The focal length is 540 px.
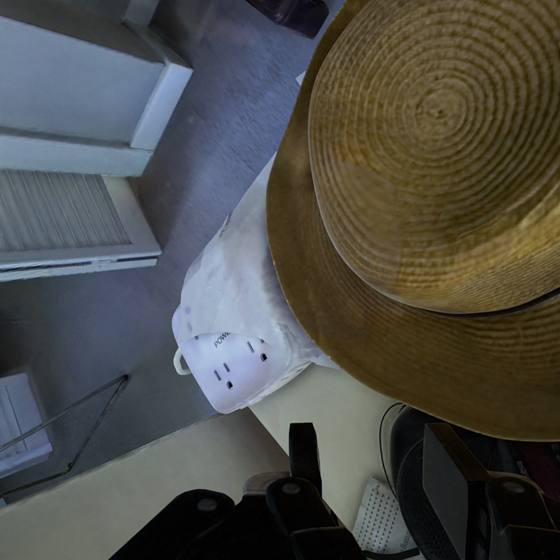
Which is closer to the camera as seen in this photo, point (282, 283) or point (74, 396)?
point (282, 283)

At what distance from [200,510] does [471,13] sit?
0.21 m

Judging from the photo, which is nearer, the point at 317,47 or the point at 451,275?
the point at 451,275

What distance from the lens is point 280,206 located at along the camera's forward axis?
0.38 meters

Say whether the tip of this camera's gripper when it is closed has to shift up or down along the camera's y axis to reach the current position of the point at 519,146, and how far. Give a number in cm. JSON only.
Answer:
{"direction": "up", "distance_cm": 10.6}

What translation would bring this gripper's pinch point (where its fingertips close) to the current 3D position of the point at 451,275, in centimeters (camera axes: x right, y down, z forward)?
(4.7, -5.6, 6.6)

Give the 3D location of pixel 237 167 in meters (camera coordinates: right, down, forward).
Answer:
(-0.102, -0.272, 1.313)

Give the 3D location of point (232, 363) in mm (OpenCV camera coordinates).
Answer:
(-37, 65, 421)

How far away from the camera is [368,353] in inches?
13.89

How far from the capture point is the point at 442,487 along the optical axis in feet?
0.49

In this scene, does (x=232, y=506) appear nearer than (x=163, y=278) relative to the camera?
Yes

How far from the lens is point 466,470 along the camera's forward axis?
0.442ft

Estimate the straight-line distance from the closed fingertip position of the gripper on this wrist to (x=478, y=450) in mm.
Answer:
166

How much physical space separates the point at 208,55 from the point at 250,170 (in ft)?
1.02

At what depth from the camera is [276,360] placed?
15.49 inches

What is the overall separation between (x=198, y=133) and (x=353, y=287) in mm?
1110

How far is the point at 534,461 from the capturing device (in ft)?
0.99

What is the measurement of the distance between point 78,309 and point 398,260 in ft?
5.50

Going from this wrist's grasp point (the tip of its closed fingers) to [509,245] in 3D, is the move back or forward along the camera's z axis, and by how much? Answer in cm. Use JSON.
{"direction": "forward", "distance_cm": 5.1}

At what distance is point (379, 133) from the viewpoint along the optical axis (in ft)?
0.83

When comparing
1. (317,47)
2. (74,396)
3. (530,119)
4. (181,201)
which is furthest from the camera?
(74,396)

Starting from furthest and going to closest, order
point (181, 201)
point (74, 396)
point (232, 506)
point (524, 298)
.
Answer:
point (74, 396) → point (181, 201) → point (524, 298) → point (232, 506)

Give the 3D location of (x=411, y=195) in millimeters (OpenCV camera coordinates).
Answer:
(58, -37, 240)

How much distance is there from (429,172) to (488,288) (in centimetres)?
6.2

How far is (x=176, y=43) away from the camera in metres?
1.39

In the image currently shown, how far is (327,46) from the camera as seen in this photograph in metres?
0.36

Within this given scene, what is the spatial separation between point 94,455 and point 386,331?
1.67 meters
